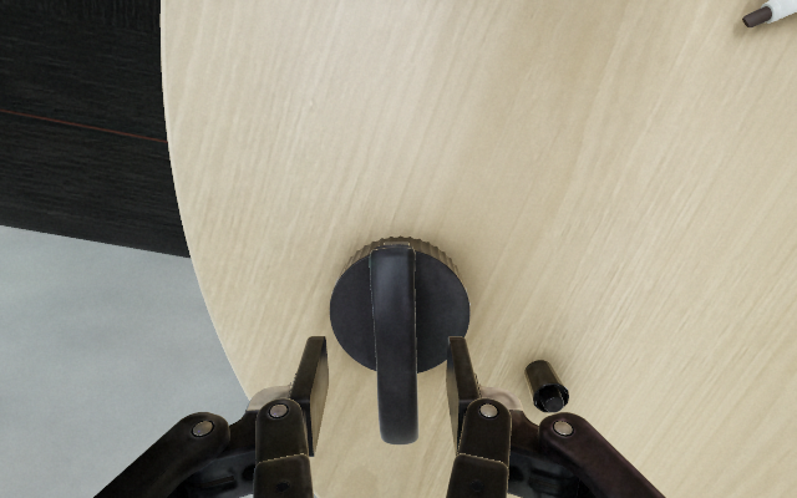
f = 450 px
- How far do the arm's fingertips sit from the black lid seen at <420, 285>? Report lengths in cm.
= 5
- Aligning with the black marker cap seen at <538, 371>. Lateral correction? Vertical correction? Report lengths in cm. Use signs: + is right and down.
= [8, 5]
- Which way should the end effector shift to line up with the surface at <780, 89>, left or right?
= right
